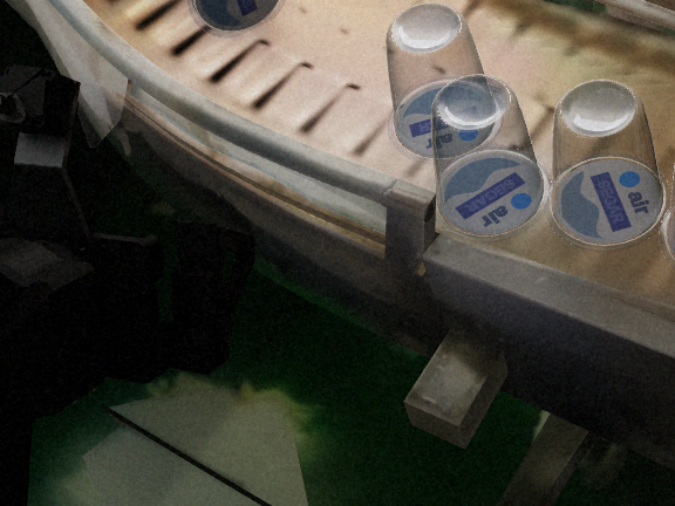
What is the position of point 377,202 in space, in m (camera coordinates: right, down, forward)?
(0.024, -0.030, 0.870)

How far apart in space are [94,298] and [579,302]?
1.016ft

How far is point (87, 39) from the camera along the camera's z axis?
99.4 centimetres

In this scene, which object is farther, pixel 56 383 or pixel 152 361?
pixel 152 361

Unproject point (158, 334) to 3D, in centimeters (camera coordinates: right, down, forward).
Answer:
(-7.8, 3.6, 64.9)

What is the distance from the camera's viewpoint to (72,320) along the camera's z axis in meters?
0.611

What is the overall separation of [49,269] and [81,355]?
3.8cm

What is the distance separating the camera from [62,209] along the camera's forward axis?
0.642m

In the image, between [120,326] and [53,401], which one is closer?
[53,401]

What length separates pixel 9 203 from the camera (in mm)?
653

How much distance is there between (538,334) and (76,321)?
0.333 m

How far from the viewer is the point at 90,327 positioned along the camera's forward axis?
0.624 metres

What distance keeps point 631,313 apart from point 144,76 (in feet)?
1.151

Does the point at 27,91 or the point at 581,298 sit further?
the point at 581,298

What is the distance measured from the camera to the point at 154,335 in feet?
2.119

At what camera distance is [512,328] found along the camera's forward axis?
34.35 inches

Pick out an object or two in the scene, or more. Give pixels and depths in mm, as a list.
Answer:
- metal side rail (663, 342): 798 mm
- curved guide rail (319, 163): 885 mm

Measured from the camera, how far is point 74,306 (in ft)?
2.005
